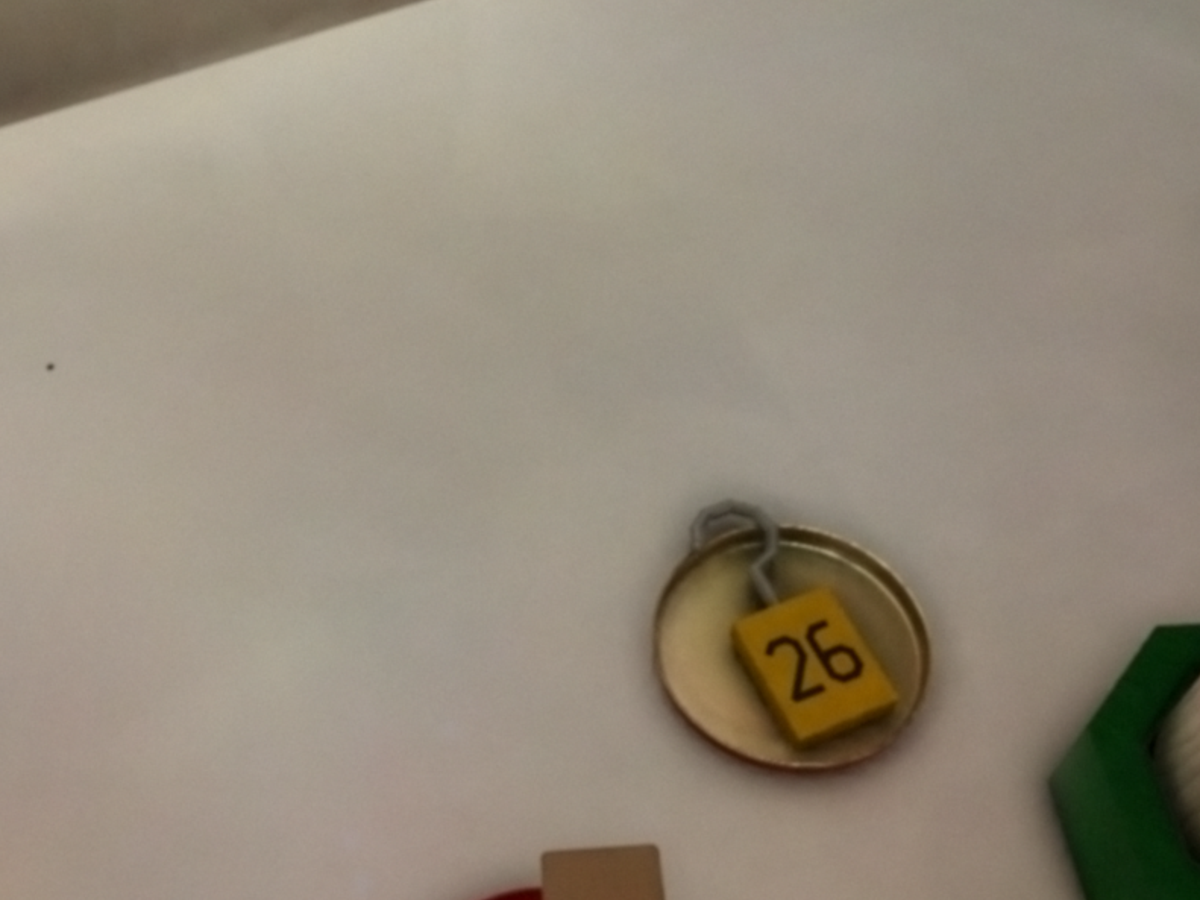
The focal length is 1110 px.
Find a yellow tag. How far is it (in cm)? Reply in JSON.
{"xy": [812, 670], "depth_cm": 25.8}
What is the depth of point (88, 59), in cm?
44.4
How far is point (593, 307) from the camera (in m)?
0.354
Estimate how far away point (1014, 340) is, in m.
0.335
